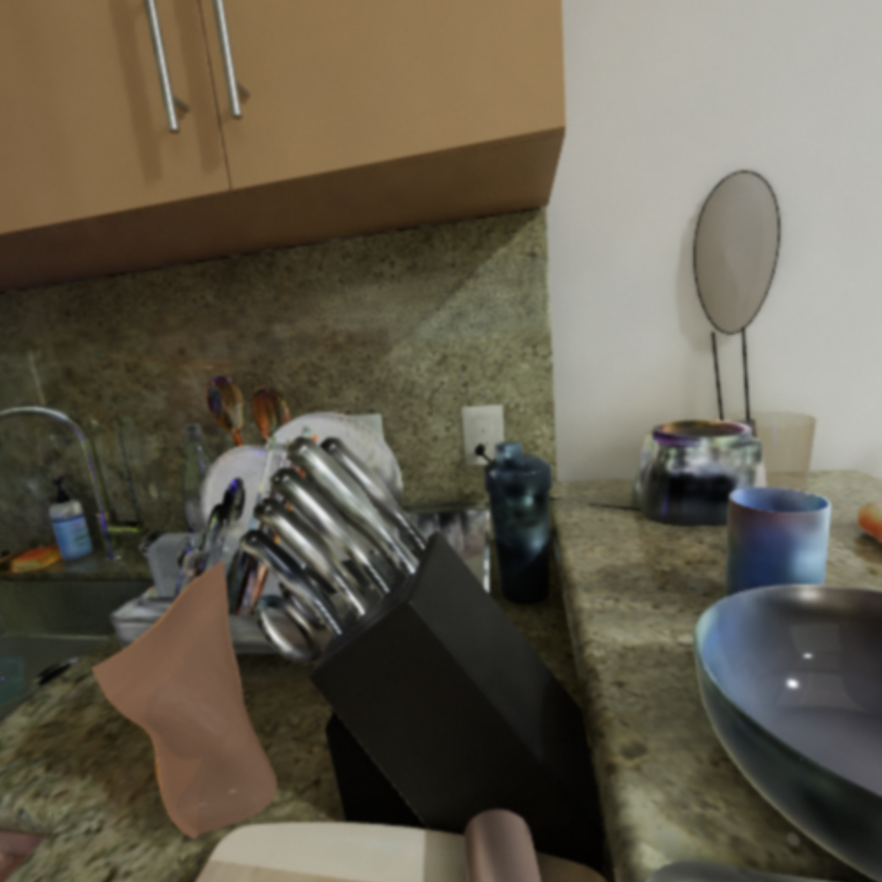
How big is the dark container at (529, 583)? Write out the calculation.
Actual size: about 23.7 cm
Opposite edges: (518, 441), (518, 603)
Size in pixels = 603 - 441 = 162 px
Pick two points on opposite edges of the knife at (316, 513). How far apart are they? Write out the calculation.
Actual size: about 12.9 cm
Opposite edges: (276, 470), (388, 591)
Size in pixels = sqrt((388 - 276)^2 + (591 - 470)^2) = 165 px
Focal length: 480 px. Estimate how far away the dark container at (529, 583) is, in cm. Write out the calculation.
Depth = focal length * actual size / size in pixels = 480 * 23.7 / 162 = 70.2 cm
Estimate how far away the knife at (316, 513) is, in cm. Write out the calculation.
Depth = focal length * actual size / size in pixels = 480 * 12.9 / 165 = 37.5 cm
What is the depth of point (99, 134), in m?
0.603
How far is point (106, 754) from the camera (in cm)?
50.7
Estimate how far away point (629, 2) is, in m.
0.726
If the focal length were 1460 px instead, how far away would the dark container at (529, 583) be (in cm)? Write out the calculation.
Depth = focal length * actual size / size in pixels = 1460 * 23.7 / 162 = 213.6 cm
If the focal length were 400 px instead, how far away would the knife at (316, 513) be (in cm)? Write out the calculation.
Depth = focal length * actual size / size in pixels = 400 * 12.9 / 165 = 31.3 cm
